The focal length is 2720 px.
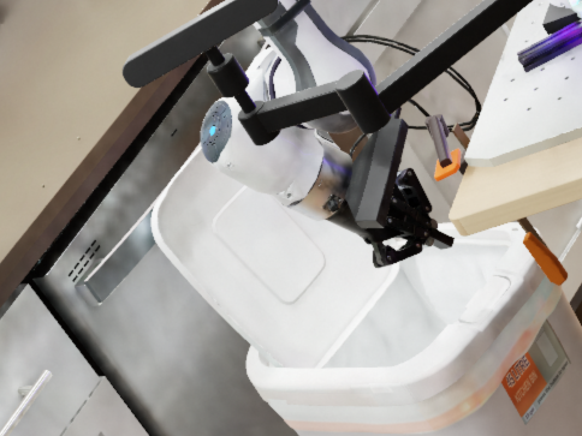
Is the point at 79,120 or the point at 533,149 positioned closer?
the point at 533,149

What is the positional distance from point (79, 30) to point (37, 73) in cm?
9.6

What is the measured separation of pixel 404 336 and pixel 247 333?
29.9cm

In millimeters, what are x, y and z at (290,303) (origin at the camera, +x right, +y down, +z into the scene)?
(-1, 111, 3535)

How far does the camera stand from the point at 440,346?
10.821 ft

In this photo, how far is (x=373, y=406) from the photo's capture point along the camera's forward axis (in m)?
3.35

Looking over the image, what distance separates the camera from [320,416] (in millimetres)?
3442

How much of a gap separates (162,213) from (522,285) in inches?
18.50

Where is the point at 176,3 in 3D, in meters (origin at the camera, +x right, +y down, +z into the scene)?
(-0.156, -0.293, 3.717)

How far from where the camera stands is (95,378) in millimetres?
3441

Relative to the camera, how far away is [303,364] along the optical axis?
3.52 m

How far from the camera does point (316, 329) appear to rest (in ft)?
11.64

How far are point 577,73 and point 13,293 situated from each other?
779mm

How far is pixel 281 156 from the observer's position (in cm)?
313.2

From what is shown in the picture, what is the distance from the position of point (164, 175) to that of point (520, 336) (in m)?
0.53

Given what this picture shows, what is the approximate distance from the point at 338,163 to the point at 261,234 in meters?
0.38

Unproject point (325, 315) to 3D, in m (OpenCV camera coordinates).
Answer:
(0.045, 0.127, 3.561)

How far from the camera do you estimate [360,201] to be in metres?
3.15

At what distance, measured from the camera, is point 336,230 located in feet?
11.78
